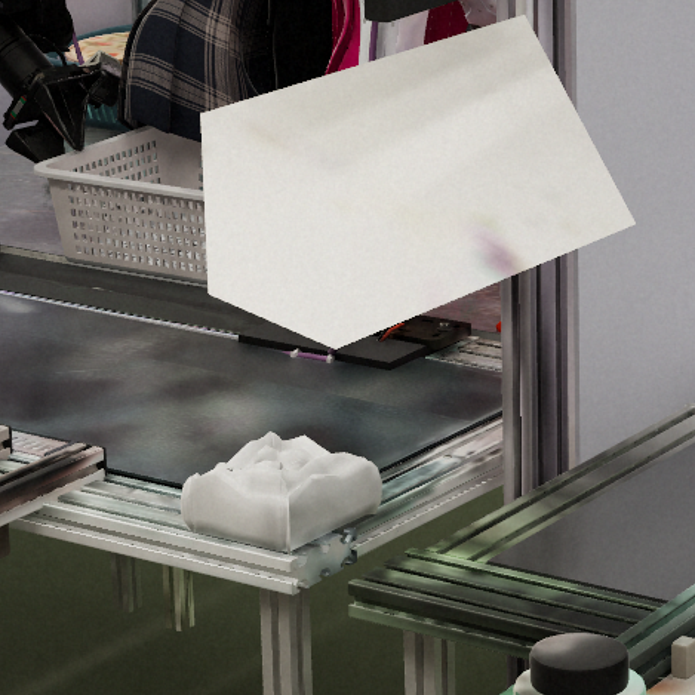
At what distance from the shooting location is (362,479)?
2.662m

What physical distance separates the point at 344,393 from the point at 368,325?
82.4cm

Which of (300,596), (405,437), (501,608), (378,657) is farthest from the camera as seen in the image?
(378,657)

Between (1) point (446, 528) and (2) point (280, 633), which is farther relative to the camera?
(1) point (446, 528)

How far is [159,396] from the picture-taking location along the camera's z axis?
299.8 cm

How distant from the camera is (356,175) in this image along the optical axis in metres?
2.315

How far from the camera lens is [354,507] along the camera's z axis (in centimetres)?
266.0

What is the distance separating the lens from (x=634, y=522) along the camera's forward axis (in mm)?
2651

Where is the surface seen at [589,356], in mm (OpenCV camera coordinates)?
(207, 8, 2787)

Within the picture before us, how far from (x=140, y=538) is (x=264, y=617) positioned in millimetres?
126

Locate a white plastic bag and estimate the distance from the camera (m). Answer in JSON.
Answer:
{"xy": [277, 503], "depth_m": 2.590}

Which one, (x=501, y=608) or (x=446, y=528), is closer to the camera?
(x=501, y=608)

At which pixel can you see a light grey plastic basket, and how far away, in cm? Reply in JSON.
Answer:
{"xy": [181, 234], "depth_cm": 334.6}

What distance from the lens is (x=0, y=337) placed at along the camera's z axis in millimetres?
3196

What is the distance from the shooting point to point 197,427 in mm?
2908

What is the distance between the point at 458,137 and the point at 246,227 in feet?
0.741

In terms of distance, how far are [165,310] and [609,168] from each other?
2.169 ft

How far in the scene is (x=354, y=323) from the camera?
7.114 ft

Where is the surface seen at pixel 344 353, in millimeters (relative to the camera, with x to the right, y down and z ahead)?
(-3, 6, 3085)
